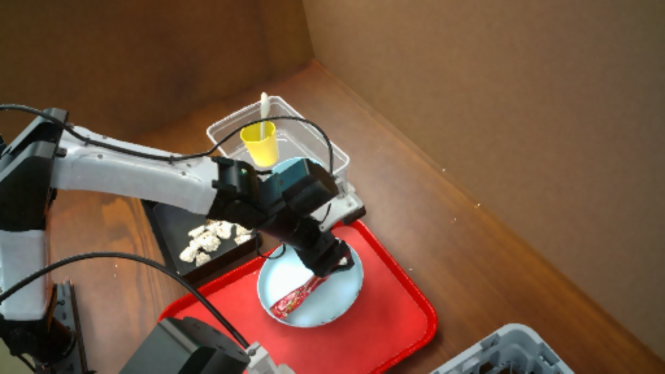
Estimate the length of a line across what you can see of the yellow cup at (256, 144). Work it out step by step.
Real size ≈ 6.5 cm
Edges: (246, 146), (276, 142)
Size in the image = sqrt((276 - 246)^2 + (146 - 142)^2) = 30 px
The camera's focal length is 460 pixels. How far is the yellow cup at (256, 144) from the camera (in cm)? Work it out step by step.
Distance = focal length * real size / size in the image = 460 * 6.5 / 30 = 99.7 cm
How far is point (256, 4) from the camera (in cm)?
119.3
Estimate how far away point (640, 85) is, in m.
0.495
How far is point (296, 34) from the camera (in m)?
1.295
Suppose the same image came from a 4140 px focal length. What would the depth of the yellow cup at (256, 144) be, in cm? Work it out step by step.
Distance = focal length * real size / size in the image = 4140 * 6.5 / 30 = 897.0 cm
